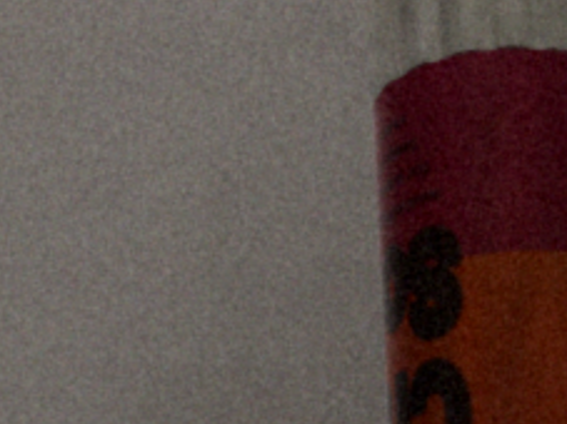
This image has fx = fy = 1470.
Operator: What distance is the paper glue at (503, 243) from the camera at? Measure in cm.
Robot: ~15 cm
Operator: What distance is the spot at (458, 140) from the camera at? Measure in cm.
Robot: ~16 cm
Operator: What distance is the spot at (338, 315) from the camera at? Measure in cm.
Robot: ~30 cm
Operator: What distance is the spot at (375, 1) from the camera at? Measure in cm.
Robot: ~18 cm
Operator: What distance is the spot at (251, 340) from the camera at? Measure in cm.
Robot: ~30 cm
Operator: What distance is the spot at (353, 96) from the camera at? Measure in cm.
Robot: ~30 cm
